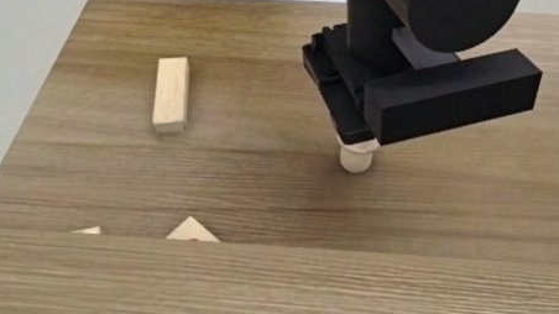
Is point (495, 240) farther from the camera than the long light wooden block at (173, 103)? Return a boolean.

False

Is point (325, 230) set back farther from the camera than point (541, 42)? Return a boolean.

False

Which is farther away in this picture, point (360, 207) or point (400, 262)?

Point (360, 207)

distance from camera to point (272, 38)?

62.8 centimeters

Please report the distance between the lens and point (210, 56).

61.6 centimeters

